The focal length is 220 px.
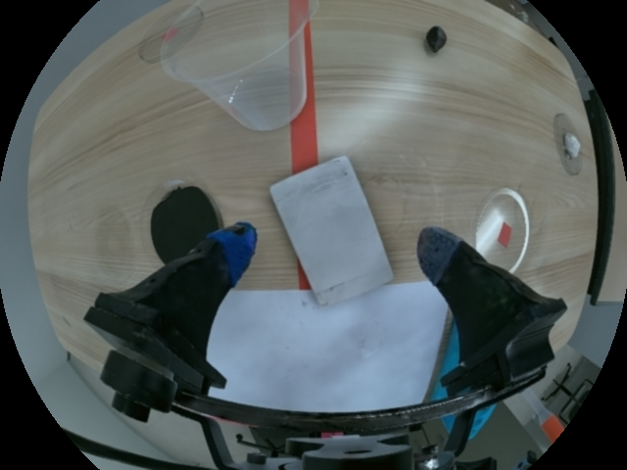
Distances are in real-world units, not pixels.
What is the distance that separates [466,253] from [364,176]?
0.101m

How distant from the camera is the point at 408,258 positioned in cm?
16.9

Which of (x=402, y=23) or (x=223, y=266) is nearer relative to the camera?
(x=223, y=266)

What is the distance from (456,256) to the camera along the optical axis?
0.284 feet

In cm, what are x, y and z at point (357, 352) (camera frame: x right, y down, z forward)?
(4.1, 11.1, 18.3)

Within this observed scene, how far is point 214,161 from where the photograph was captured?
163mm

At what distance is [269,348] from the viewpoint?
185 millimetres

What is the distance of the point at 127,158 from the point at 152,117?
0.168 ft

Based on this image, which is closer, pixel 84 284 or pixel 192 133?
pixel 192 133

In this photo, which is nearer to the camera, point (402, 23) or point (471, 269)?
point (471, 269)

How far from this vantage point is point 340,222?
0.154 m

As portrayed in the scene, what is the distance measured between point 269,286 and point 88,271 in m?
0.276

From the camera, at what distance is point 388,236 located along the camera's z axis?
167mm

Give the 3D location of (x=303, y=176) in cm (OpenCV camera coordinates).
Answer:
(-0.7, -4.1, 15.0)

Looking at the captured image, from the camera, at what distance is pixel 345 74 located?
0.489 ft

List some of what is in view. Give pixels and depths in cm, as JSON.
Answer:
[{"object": "light grey rectangular block", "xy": [334, 209], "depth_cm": 15.3}, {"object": "clear plastic beaker", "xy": [256, 66], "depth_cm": 7.0}, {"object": "dark mineral", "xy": [433, 35], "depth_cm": 12.2}]

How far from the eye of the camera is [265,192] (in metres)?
0.165

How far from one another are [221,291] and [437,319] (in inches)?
7.41
